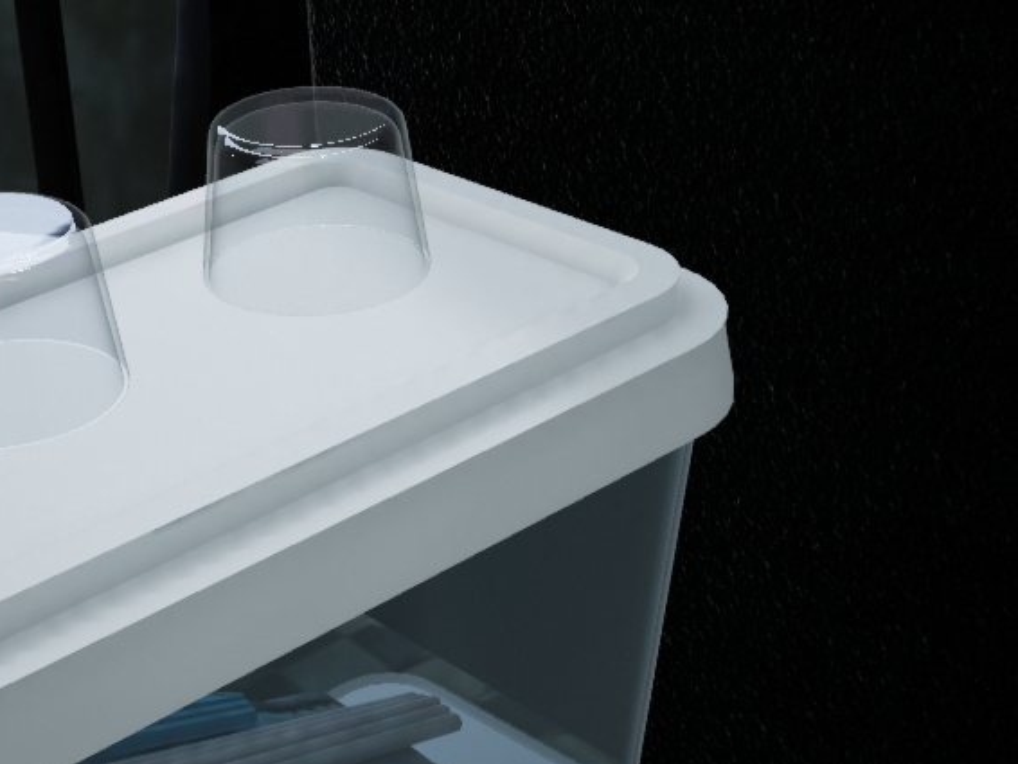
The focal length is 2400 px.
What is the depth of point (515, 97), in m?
0.991
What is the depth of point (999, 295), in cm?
83.1
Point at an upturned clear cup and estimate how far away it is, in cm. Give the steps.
Location: (288, 241)
Opposite edges: (205, 201), (420, 201)
Span in the image = 420 − 205 = 215 px
True span ≈ 7.3 cm
Depth = focal length × true span ÷ span in the image = 2400 × 7.3 ÷ 215 = 81.5 cm
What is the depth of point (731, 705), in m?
1.019
